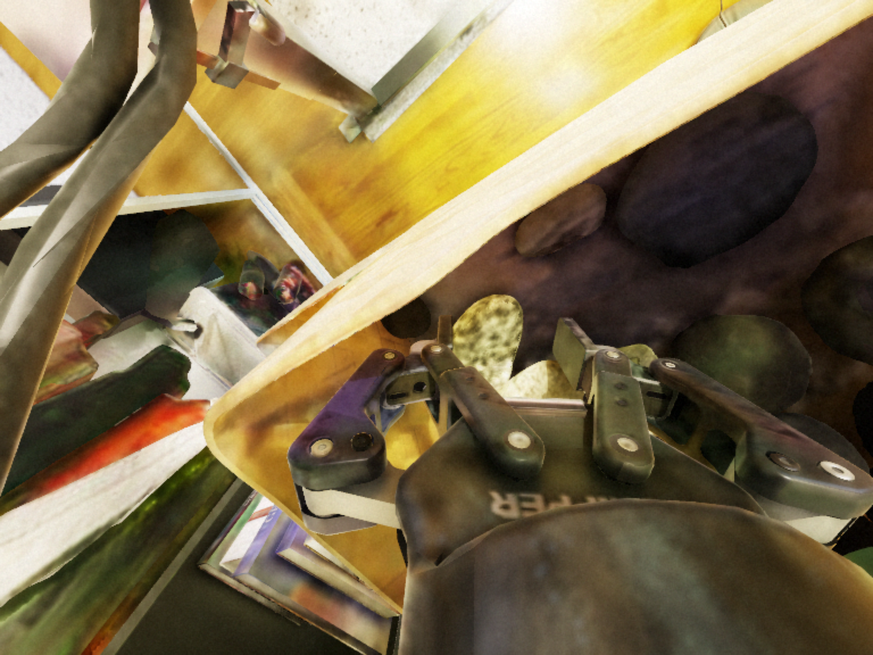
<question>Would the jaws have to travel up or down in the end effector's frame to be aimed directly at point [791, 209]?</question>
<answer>Up</answer>
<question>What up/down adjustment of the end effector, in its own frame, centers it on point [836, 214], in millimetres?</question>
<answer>60 mm up</answer>
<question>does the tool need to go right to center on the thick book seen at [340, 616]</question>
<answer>No</answer>
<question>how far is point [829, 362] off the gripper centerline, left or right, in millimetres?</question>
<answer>210 mm to the right</answer>
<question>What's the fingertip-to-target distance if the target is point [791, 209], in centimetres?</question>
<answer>15.9 cm</answer>
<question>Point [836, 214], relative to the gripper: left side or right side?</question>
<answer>Right</answer>
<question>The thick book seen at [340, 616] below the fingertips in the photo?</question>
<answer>Yes</answer>
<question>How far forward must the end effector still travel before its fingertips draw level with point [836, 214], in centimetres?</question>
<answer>1.8 cm</answer>
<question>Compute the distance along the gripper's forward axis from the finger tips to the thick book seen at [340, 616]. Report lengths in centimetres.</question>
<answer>0.8 cm</answer>
